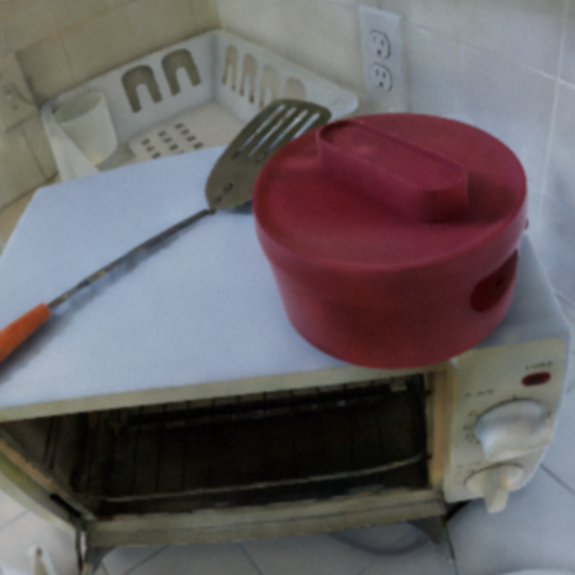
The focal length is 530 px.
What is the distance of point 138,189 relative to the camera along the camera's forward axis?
373mm

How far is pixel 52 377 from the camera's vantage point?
264mm

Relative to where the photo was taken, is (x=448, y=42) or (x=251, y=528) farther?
(x=448, y=42)

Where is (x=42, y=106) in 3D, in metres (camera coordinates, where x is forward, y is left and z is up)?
(0.780, 0.409, 0.288)

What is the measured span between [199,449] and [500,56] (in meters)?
0.406

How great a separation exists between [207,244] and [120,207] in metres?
0.093

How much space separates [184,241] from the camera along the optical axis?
31.7 centimetres

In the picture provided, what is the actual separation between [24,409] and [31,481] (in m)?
0.104

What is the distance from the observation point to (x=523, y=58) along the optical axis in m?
0.368

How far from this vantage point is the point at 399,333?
206 mm

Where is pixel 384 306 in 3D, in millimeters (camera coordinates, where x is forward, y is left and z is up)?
(194, -36, -7)

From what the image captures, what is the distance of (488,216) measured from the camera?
196 mm

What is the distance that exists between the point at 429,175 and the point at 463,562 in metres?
0.284

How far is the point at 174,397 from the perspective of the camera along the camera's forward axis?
0.251 meters

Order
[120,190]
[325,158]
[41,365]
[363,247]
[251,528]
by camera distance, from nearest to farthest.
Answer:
[363,247]
[325,158]
[41,365]
[251,528]
[120,190]

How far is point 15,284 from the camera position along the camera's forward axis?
1.078 ft
